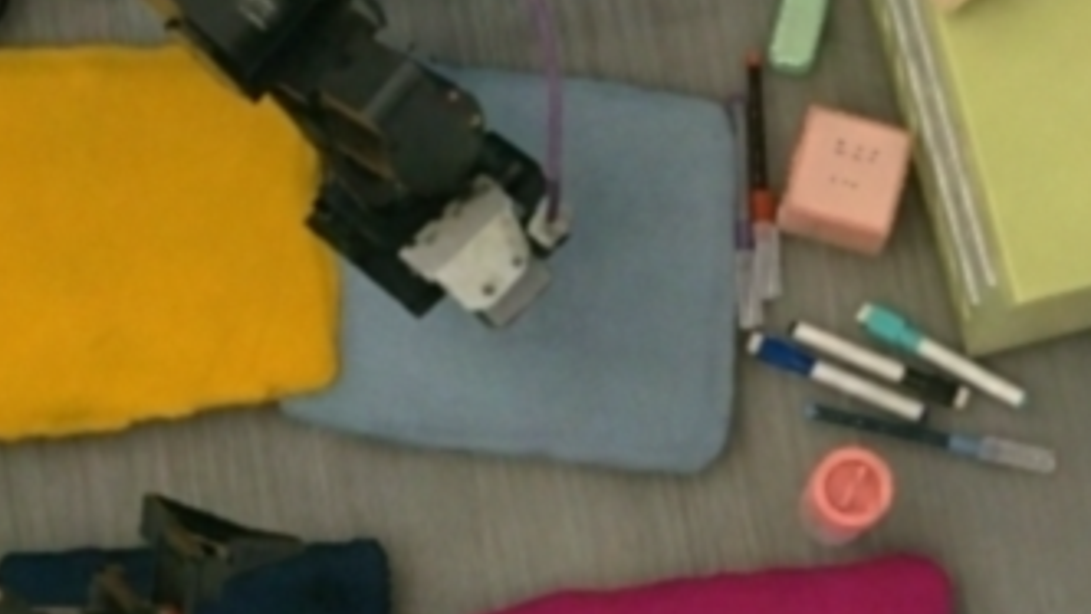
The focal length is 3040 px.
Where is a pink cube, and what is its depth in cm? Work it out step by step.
Location: (833, 185)
Edges: (792, 165), (899, 195)
Apparent span = √((899 - 792)² + (195 - 165)²) = 111 px
Actual span ≈ 6.3 cm
Depth = focal length × actual span / apparent span = 3040 × 6.3 / 111 = 172.5 cm
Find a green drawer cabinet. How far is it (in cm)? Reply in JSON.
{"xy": [1059, 119], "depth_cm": 161.9}
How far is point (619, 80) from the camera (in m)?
1.776
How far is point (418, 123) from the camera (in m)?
1.455
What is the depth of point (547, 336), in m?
1.719
